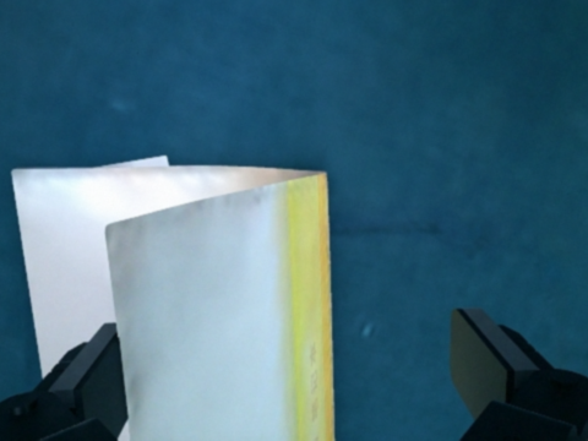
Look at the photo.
Query: Can you measure the spot at <53, 331> to the spot at <91, 224>?
A. 9.4 cm
B. 15.1 cm
C. 24.3 cm
D. 5.8 cm
Result: D
Query: Is the spot at <165, 437> farther from the camera than the spot at <246, 177>, or is it the other way around?
A. the spot at <165, 437>
B. the spot at <246, 177>
Result: B
Query: How far into the scene is the spot at <586, 430>, counting from the camera?
A. 6.0 cm
B. 8.8 cm
C. 13.0 cm
Result: B
Query: How far into the scene is the spot at <174, 230>, counting from the camera?
A. 14.9 cm
B. 9.1 cm
C. 3.4 cm
D. 5.6 cm
Result: A
Query: how far away is the spot at <91, 224> from the camera in this shot
A. 89.7 cm
B. 25.7 cm
C. 48.0 cm
Result: B
